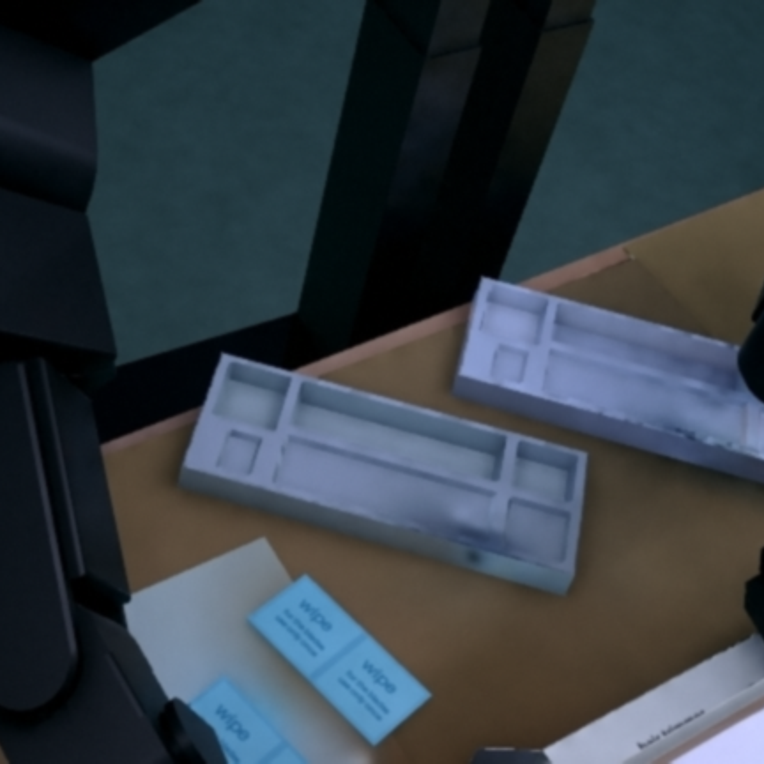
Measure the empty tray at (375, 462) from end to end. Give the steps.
True span ~ 25.0 cm
Endpoints: (198, 418), (579, 525)
Span in pixels = sqrt((579 - 198)**2 + (525 - 418)**2) = 396 px
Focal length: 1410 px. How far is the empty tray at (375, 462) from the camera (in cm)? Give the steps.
Depth = focal length * true span / span in pixels = 1410 * 25.0 / 396 = 89.0 cm
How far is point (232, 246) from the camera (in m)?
2.094
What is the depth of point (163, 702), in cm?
59.2
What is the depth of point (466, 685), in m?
0.832
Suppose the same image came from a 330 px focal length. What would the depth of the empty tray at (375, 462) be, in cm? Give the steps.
Depth = focal length * true span / span in pixels = 330 * 25.0 / 396 = 20.8 cm
